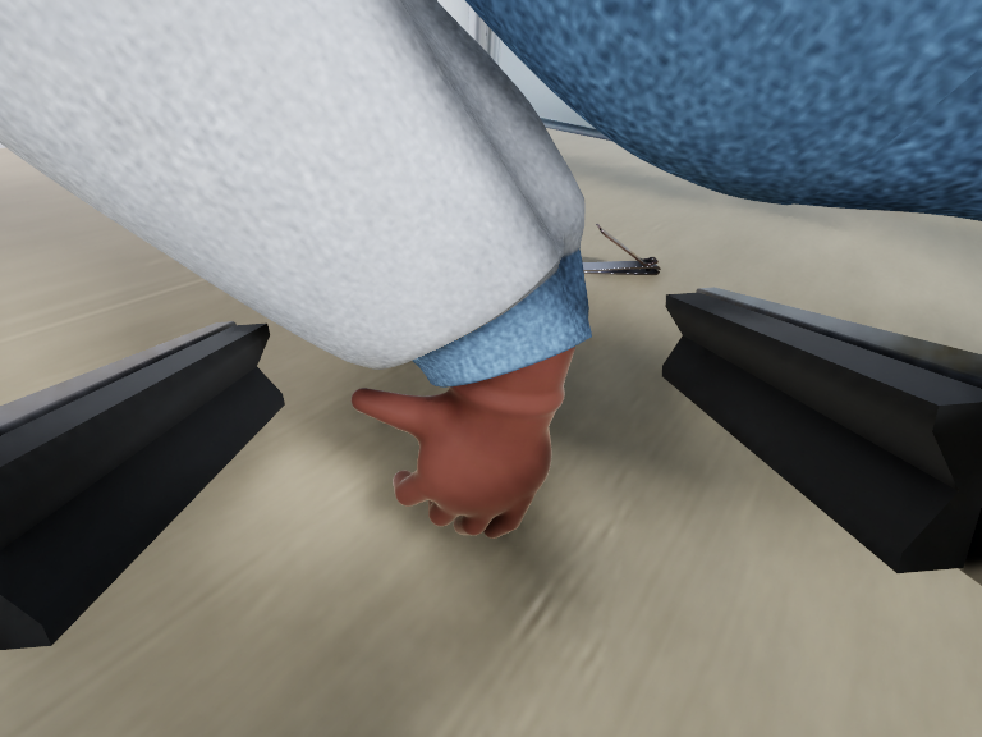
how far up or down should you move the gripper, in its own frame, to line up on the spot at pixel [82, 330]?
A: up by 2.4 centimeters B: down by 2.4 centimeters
B
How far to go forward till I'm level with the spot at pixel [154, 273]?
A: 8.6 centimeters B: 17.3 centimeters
B
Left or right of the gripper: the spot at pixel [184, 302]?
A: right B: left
B
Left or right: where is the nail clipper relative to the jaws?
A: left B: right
B
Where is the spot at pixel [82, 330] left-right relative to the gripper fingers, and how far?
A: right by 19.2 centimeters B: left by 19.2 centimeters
B
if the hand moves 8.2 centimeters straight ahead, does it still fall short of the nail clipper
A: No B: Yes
B
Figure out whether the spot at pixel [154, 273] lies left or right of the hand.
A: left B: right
A
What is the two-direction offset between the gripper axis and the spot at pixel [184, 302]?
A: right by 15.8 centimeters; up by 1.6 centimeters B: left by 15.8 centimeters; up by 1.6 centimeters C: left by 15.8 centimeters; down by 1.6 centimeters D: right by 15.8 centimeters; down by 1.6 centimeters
C
